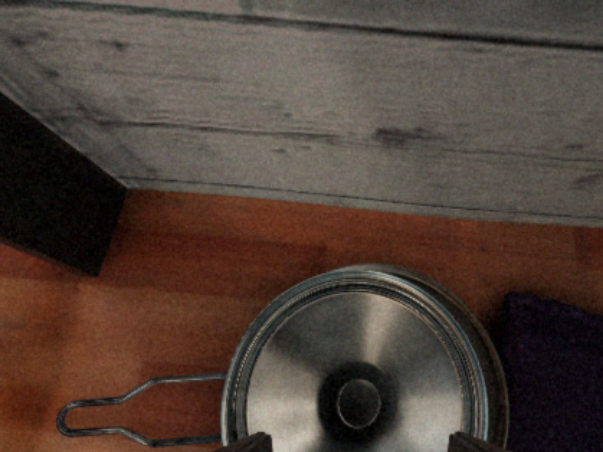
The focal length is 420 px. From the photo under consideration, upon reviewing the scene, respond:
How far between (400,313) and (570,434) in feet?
0.264

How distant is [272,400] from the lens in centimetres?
15.6

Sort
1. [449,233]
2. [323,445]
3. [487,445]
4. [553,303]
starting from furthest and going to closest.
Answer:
[449,233]
[553,303]
[323,445]
[487,445]

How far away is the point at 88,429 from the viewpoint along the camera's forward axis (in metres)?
0.163

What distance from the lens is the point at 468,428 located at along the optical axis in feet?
0.483

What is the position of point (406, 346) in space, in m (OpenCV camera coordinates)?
(0.040, 0.045, 0.157)

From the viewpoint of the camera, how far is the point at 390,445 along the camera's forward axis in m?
0.146

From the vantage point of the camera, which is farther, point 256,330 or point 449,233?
point 449,233

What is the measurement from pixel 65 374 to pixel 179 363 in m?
0.048

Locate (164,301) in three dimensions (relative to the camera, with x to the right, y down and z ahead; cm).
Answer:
(-6.0, 3.4, 20.3)

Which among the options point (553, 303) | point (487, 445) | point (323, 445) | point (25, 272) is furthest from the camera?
point (25, 272)

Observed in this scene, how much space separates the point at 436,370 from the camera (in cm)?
15.4

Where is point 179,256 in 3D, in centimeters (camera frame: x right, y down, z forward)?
(-5.6, 1.4, 20.9)

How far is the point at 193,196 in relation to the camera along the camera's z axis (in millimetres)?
218

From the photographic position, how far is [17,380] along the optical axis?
201 mm

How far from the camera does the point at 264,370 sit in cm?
16.0

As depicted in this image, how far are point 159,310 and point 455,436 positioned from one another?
0.153m

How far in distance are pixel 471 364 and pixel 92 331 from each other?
0.530 ft

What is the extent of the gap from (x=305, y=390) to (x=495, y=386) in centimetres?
6.9

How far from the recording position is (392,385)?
0.496 feet

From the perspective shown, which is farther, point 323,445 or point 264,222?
point 264,222

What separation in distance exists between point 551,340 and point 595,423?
0.033 m

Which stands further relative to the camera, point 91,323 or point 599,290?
point 91,323
